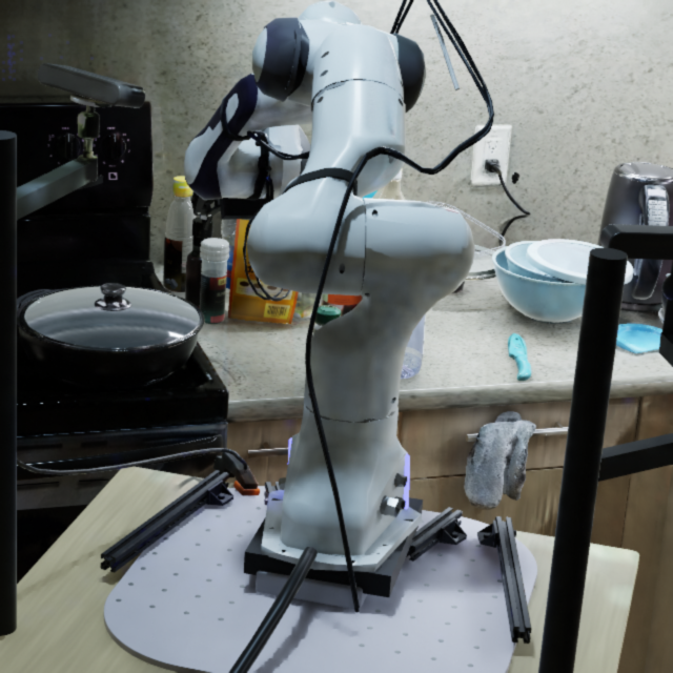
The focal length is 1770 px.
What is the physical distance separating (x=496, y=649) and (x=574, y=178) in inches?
63.73

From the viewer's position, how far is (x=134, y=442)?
100.16 inches

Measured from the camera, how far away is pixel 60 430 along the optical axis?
2.502 m

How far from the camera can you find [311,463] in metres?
2.026

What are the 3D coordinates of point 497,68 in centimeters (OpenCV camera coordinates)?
(29.7, -49.3, 326.1)

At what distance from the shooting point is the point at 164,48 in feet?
10.013

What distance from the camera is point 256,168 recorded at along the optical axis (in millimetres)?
2548

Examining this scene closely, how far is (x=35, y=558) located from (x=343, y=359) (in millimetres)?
775

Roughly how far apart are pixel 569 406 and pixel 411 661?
1.064 meters

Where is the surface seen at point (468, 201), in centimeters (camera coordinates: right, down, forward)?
(24.9, -25.5, 334.1)

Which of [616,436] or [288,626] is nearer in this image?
[288,626]

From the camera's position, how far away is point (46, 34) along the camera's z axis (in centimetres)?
298.0

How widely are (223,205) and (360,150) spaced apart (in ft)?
2.246

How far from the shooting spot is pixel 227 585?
80.04 inches

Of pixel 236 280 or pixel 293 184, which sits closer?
pixel 293 184

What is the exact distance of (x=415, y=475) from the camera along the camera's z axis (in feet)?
9.359

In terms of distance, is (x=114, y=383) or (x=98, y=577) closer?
(x=98, y=577)

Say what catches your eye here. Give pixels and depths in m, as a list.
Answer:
- light blue bowl (516, 288): 3.036 m
- towel (497, 460): 2.824 m
- glass lid (129, 329): 2.545 m
- frying pan (145, 371): 2.540 m
